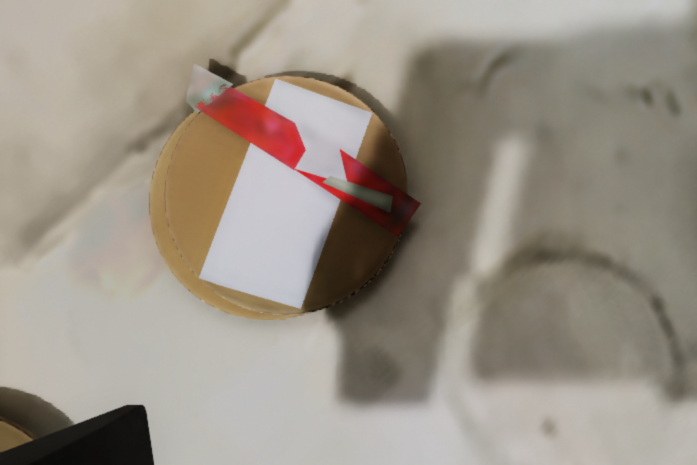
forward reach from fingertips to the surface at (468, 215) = 6.7 cm
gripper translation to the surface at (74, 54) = left: 8.2 cm, up: 5.1 cm, forward: 8.5 cm
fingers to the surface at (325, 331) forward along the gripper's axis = 5.4 cm
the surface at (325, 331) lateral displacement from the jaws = left: 2.2 cm
